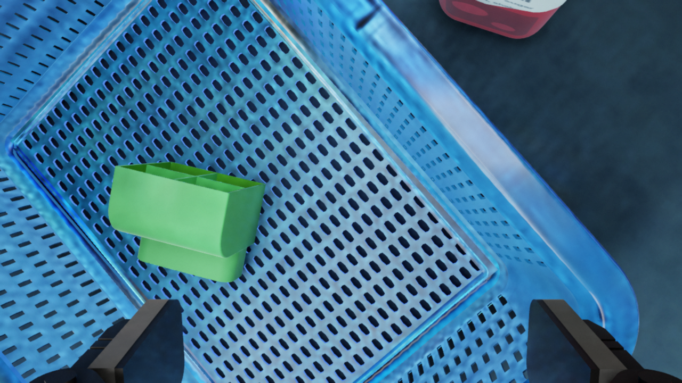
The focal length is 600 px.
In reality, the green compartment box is 8.5 cm wide.
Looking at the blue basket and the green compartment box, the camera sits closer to the blue basket.
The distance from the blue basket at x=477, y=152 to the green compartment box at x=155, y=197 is 16.3 cm.
